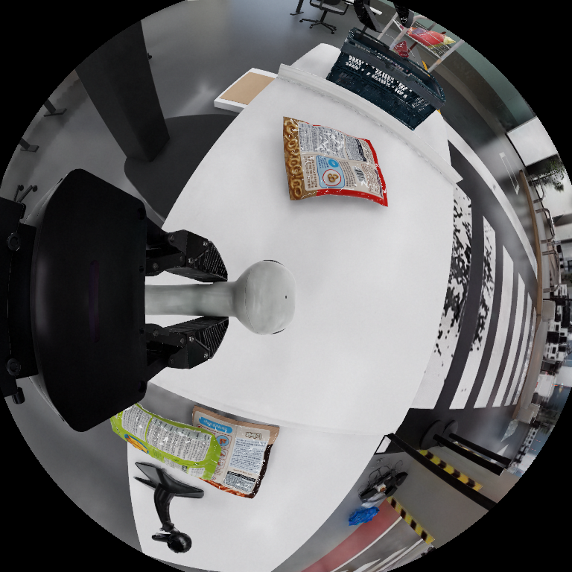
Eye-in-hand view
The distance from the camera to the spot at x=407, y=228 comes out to 38.6 centimeters.
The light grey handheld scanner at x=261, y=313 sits 14.7 centimeters from the camera.
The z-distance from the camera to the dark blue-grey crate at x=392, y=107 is 37.7 centimeters.
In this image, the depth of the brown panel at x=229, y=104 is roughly 101.5 centimeters.
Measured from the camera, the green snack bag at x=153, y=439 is 21.9 centimeters away.
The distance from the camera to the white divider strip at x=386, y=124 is 38.9 centimeters.
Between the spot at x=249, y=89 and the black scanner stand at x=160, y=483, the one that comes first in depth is the black scanner stand at x=160, y=483.
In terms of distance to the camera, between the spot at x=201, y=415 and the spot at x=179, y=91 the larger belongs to the spot at x=179, y=91.
